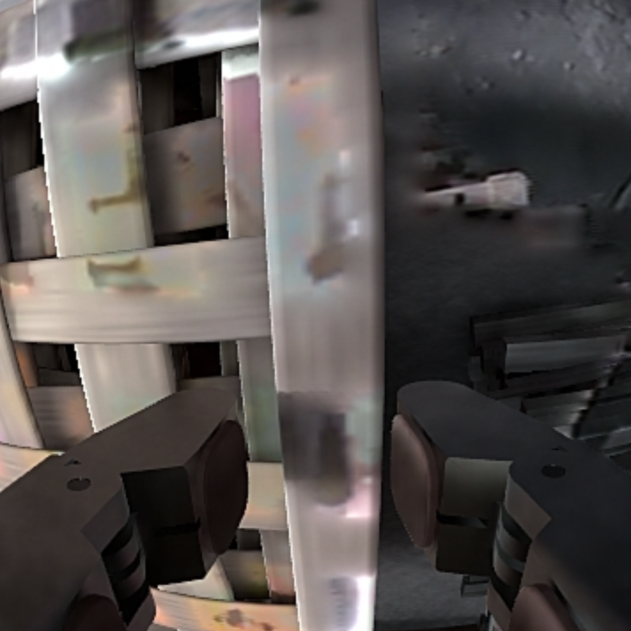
Comparing pixel (327, 410) and pixel (571, 415), the more distant object is pixel (571, 415).
Going straight from pixel (286, 155) to pixel (148, 25) covers 6.0cm.
Relative to the camera, pixel (541, 456) sits at a depth of 8.4cm.
The actual distance between pixel (70, 153) and pixel (571, 415) is close to 32.0cm.
